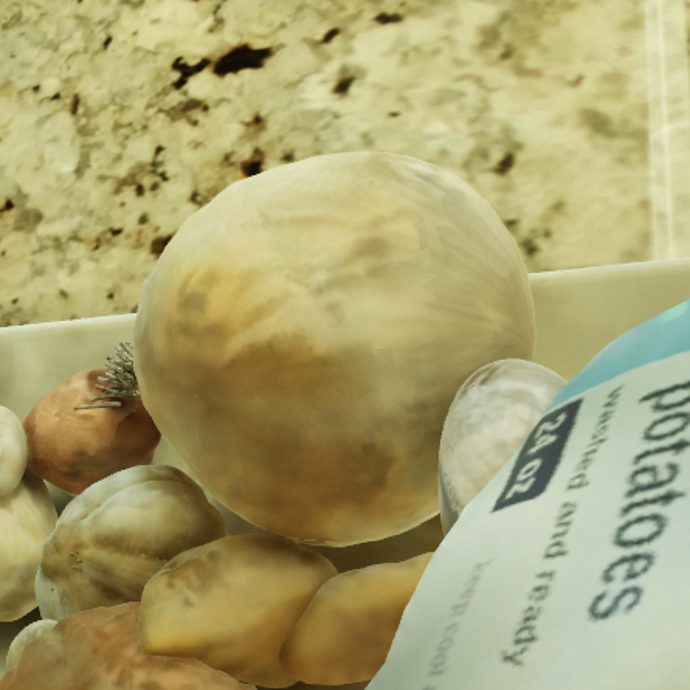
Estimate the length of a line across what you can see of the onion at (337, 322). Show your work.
Actual span ≈ 9.1 cm
Opposite edges: (224, 505), (435, 164)
Span in the image = √((435 - 224)² + (505 - 164)²) = 401 px
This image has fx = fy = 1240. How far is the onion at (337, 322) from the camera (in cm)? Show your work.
Depth = focal length · actual span / span in the image = 1240 · 9.1 / 401 = 28.1 cm
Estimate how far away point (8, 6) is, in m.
0.49
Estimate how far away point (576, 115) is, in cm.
38.8
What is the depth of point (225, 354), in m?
0.26
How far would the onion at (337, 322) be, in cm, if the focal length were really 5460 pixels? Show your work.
Depth = focal length · actual span / span in the image = 5460 · 9.1 / 401 = 123.9 cm
